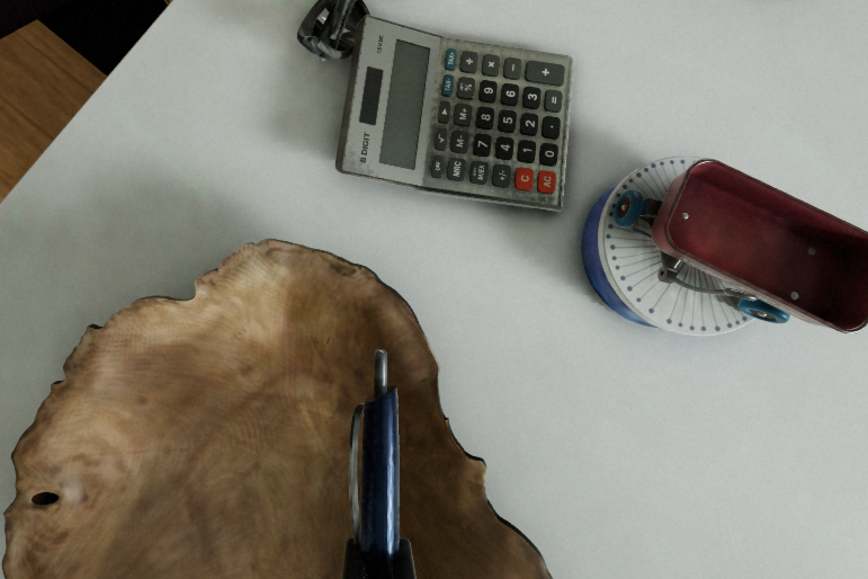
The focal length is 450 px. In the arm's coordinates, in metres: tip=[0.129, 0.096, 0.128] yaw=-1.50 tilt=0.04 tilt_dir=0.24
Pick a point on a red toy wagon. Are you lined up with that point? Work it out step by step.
Red toy wagon: at (724, 234)
Spot straight below the gripper: (380, 453)
Offset right in the image ≈ 0.175 m
Offset up in the image ≈ 0.118 m
Image right, in the arm's axes = (cos(yaw), sin(yaw)) = (cos(-1.50), sin(-1.50)) = (0.071, -0.997)
Image up, in the arm's axes = (-sin(yaw), cos(yaw)) = (0.997, 0.071)
Move = offset right × image right + offset up × image up = 0.175 × (0.071, -0.997) + 0.118 × (0.997, 0.071) = (0.130, -0.166) m
Goal = tip + move = (0.129, 0.096) + (0.130, -0.166) = (0.259, -0.070) m
Length of the move = √(0.130² + (-0.166)²) = 0.211 m
Lined up (within 0.02 m)? 0.211 ≥ 0.02, so no
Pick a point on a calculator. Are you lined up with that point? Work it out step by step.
Calculator: at (408, 132)
Spot straight below the gripper: (380, 453)
Offset right in the image ≈ 0.016 m
Offset up in the image ≈ 0.187 m
Image right, in the arm's axes = (cos(yaw), sin(yaw)) = (cos(-1.50), sin(-1.50)) = (0.071, -0.997)
Image up, in the arm's axes = (-sin(yaw), cos(yaw)) = (0.997, 0.071)
Move = offset right × image right + offset up × image up = 0.016 × (0.071, -0.997) + 0.187 × (0.997, 0.071) = (0.188, -0.003) m
Goal = tip + move = (0.129, 0.096) + (0.188, -0.003) = (0.317, 0.093) m
Length of the move = √(0.188² + (-0.003)²) = 0.188 m
Lined up (within 0.02 m)? 0.188 ≥ 0.02, so no
